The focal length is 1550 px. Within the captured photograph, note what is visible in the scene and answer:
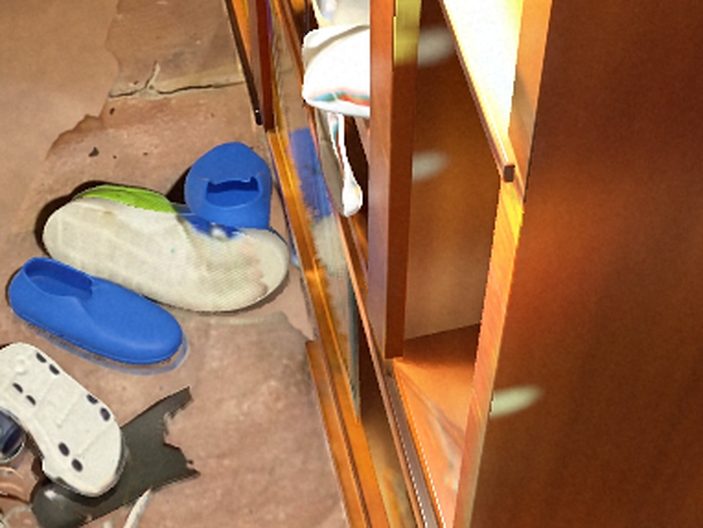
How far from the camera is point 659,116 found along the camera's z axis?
1.836 feet

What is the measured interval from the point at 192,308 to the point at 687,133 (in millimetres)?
1132

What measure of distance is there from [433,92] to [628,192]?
256 mm

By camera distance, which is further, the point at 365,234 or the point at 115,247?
the point at 115,247

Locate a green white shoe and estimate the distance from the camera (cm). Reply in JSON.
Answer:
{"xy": [140, 221], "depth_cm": 164.5}

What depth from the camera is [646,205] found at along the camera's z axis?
0.61 metres

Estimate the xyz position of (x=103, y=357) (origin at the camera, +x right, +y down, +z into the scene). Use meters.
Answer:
(-0.263, 0.100, 1.649)

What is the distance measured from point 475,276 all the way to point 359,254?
129 millimetres

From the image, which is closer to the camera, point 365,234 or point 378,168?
point 378,168

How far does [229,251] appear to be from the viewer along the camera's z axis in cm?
163.6

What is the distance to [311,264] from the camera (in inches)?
61.23

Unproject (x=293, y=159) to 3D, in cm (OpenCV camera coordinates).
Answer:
(-5.7, -10.3, 152.1)

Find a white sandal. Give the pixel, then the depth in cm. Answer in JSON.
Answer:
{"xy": [34, 394], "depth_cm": 158.5}

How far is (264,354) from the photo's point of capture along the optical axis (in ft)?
5.42

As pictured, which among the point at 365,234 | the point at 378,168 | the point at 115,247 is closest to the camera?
the point at 378,168

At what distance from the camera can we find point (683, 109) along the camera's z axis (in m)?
0.56

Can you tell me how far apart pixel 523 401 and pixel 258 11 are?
2.651 feet

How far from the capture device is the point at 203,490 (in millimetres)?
1571

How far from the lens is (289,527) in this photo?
1551 mm
